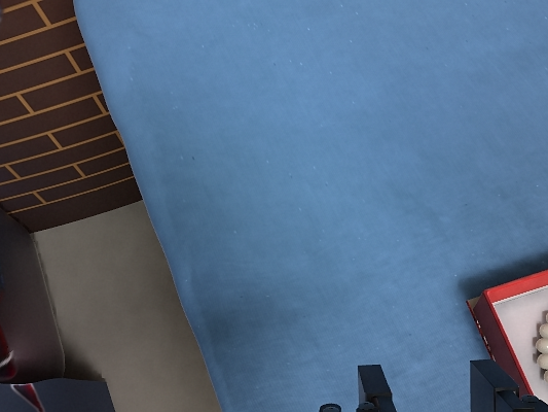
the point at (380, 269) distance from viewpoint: 392 mm
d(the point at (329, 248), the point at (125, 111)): 191 mm
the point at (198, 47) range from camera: 475 mm
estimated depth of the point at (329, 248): 402 mm
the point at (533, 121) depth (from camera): 428 mm
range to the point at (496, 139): 427 mm
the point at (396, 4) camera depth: 484 mm
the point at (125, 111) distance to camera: 460 mm
